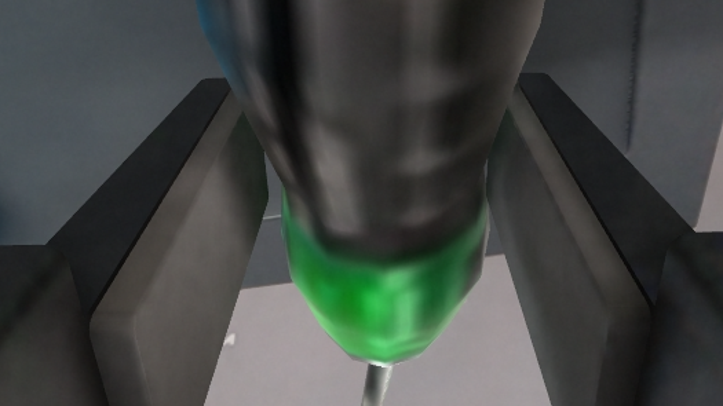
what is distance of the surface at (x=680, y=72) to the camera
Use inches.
4.7
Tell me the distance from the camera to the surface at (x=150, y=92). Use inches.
5.0
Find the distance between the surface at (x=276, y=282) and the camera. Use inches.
7.5
